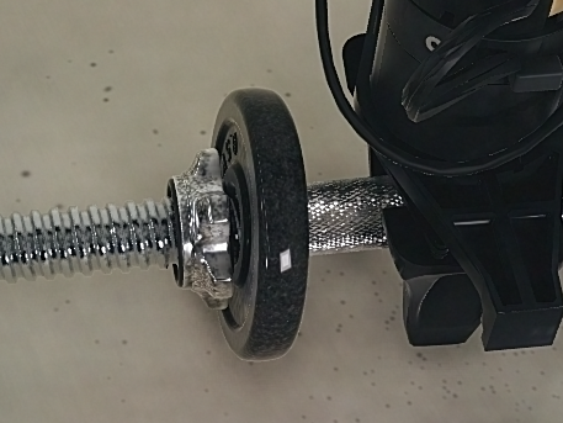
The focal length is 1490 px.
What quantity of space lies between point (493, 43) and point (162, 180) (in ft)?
0.675

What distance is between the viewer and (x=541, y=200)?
0.444 metres

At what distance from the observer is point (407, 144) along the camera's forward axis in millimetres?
448

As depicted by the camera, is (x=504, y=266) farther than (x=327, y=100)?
No

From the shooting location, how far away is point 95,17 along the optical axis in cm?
63.8

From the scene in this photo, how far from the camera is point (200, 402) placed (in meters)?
0.517

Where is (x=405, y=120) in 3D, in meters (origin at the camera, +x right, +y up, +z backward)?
(0.037, 0.027, -0.442)

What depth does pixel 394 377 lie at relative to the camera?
1.731 ft

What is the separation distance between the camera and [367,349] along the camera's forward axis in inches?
21.05

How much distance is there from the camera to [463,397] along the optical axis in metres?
0.524

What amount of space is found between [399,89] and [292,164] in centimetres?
4.8

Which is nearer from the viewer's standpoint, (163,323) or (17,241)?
(17,241)

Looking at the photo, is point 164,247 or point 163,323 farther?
point 163,323

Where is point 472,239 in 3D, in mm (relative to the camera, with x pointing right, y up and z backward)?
(55, -8, -433)

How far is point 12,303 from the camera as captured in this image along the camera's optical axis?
54.0cm

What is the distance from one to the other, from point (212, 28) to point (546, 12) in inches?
10.10

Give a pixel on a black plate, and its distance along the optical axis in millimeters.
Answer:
(256, 142), 470 millimeters

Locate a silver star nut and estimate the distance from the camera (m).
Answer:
[206, 184], 0.492 m

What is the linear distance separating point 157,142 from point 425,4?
0.684 ft
